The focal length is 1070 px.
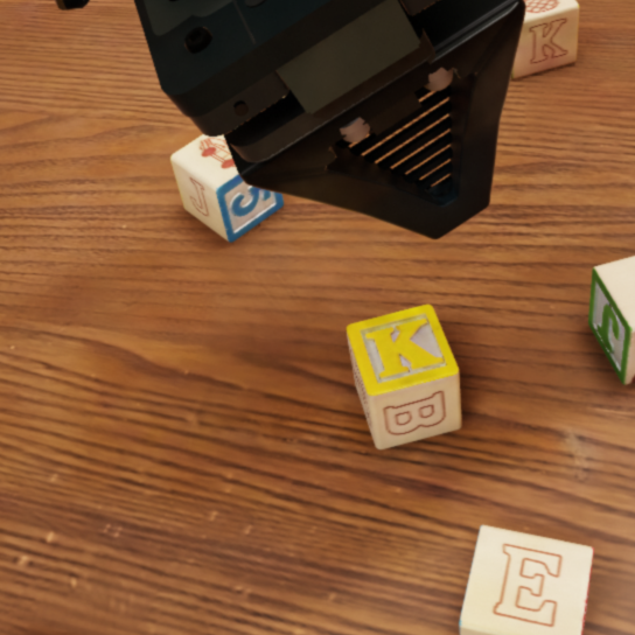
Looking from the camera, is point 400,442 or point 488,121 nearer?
point 488,121

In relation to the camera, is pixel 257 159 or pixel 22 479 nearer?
pixel 257 159

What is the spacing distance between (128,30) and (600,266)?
293mm

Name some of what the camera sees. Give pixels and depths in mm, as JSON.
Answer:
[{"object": "wooden alphabet block", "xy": [510, 599], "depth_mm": 280}, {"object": "yellow topped cube", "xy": [406, 343], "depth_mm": 340}]

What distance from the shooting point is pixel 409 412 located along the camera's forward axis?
0.339 metres

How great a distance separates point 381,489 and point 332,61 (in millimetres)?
176

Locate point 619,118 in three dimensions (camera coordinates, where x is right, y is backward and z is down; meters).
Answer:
(0.125, -0.443, -0.082)

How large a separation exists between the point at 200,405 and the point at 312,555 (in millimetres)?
72

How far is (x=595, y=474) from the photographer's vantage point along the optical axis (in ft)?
1.101

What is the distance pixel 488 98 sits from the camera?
0.779ft

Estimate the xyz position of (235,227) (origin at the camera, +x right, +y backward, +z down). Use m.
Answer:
(-0.032, -0.420, -0.036)

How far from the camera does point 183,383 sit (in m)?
0.380

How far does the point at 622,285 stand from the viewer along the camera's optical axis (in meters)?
0.345

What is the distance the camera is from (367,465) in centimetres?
34.8

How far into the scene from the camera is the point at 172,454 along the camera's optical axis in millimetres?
361

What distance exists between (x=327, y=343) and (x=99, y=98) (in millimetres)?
194

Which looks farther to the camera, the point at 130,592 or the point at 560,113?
the point at 560,113

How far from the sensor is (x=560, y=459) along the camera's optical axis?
341 mm
